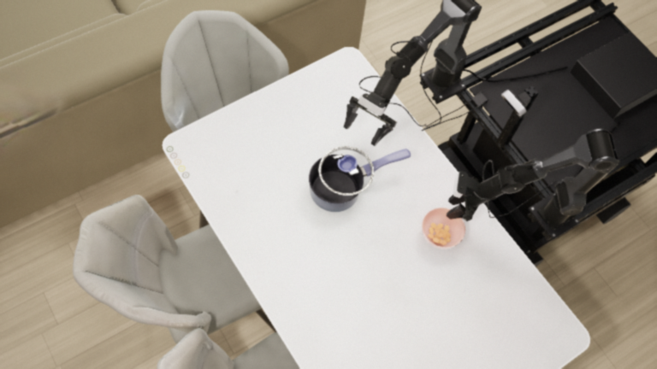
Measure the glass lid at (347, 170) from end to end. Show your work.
Actual size ≈ 16.5 cm
Endpoints: (319, 170), (373, 170)
Apparent size = 373 - 319 = 54 px
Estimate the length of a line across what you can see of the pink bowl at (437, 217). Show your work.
Actual size ≈ 12.9 cm
Endpoints: (421, 228), (465, 228)
Apparent size = 465 - 421 = 44 px
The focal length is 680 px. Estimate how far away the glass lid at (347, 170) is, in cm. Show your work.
Depth = focal length × actual size / apparent size = 680 × 16.5 / 54 = 207.8 cm
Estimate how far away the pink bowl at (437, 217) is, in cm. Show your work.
Depth = focal length × actual size / apparent size = 680 × 12.9 / 44 = 199.4 cm
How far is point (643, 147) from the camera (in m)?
2.294
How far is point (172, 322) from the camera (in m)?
1.890
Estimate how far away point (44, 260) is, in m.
2.767
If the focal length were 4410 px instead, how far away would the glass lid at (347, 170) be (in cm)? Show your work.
Depth = focal length × actual size / apparent size = 4410 × 16.5 / 54 = 1347.5 cm
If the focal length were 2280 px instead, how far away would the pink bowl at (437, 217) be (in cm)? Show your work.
Depth = focal length × actual size / apparent size = 2280 × 12.9 / 44 = 668.5 cm
